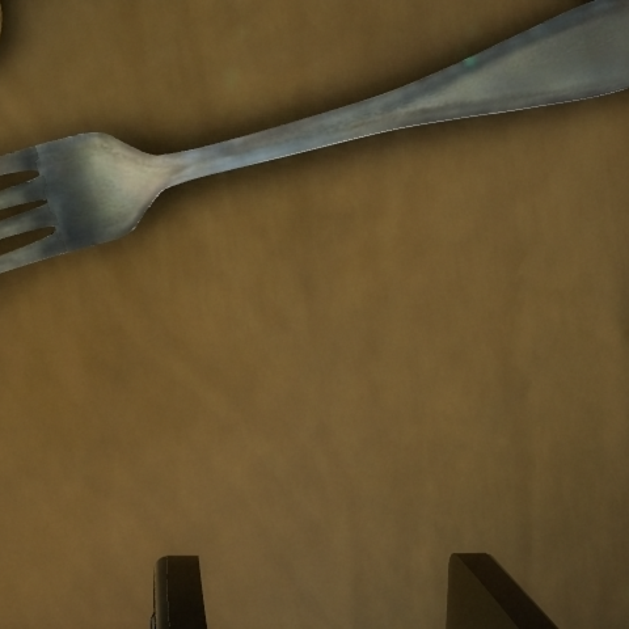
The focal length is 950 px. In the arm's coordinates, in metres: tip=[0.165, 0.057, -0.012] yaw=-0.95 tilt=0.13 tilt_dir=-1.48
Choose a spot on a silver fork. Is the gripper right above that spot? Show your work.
Silver fork: at (91, 206)
Where the gripper would land: (228, 443)
Gap right in the picture ≈ -0.035 m
Gap up in the picture ≈ 0.062 m
Picture right, in the arm's axes = (cos(yaw), sin(yaw)) = (cos(-0.95), sin(-0.95)) = (0.582, -0.813)
Picture up, in the arm's axes = (-sin(yaw), cos(yaw)) = (0.813, 0.582)
Move = gap right * picture right + gap up * picture up = -0.035 * (0.582, -0.813) + 0.062 * (0.813, 0.582) = (0.030, 0.065) m
Goal = tip + move = (0.165, 0.057) + (0.030, 0.065) = (0.195, 0.122) m
Distance to move = sqrt(0.030^2 + 0.065^2) = 0.072 m
Lined up (within 0.02 m)? 0.072 >= 0.02, so no
